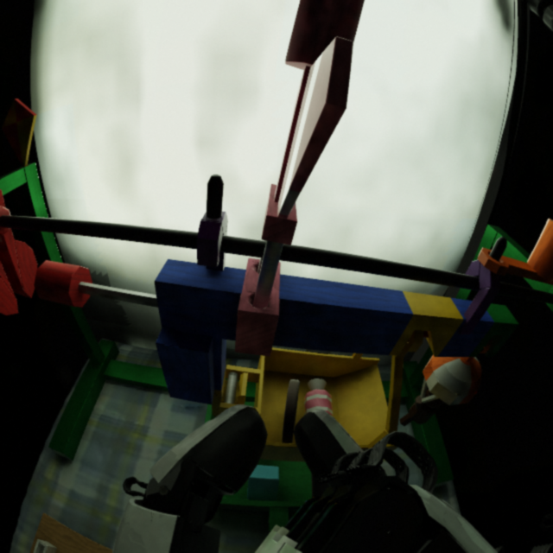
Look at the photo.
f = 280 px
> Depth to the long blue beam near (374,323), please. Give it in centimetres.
12.3
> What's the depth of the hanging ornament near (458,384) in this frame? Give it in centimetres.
14.6
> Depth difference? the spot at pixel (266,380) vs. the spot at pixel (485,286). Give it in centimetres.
10.0
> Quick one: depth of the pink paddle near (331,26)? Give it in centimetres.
5.7
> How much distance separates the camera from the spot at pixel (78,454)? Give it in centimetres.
22.9
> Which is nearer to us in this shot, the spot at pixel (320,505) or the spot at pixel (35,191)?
spot at pixel (320,505)
